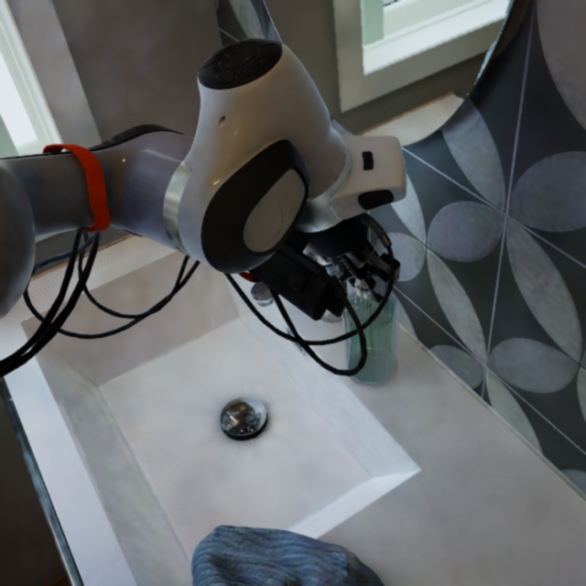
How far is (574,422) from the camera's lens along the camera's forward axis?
2.282 ft

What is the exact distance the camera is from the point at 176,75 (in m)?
1.046

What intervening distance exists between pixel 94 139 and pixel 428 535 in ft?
2.391

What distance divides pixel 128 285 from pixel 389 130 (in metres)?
0.545

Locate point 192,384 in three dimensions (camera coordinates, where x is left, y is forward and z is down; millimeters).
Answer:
(159, 1077, 145)

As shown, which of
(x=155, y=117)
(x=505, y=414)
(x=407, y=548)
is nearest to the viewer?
(x=407, y=548)

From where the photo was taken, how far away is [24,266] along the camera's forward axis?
1.274 feet

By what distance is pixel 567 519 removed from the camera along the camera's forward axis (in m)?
0.721

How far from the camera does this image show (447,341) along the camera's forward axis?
2.800 ft

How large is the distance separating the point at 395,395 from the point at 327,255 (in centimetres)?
26.6

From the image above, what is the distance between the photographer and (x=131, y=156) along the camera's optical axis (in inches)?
22.10

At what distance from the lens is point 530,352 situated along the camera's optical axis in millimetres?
708

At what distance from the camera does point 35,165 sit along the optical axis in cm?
49.8

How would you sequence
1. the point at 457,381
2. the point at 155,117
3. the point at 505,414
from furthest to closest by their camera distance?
the point at 155,117 > the point at 457,381 > the point at 505,414

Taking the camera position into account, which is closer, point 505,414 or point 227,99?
point 227,99

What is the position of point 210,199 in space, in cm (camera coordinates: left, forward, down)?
(6.2, 50.5, -7.0)

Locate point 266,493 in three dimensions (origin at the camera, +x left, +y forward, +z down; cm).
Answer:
(3.5, 92.2, 27.3)

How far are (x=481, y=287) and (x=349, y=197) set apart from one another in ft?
0.712

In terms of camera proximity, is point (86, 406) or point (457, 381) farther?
point (86, 406)

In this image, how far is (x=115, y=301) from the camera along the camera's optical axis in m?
1.092

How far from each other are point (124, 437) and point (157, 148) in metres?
0.581

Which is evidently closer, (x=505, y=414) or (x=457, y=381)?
(x=505, y=414)

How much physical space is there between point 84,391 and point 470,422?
57.1cm
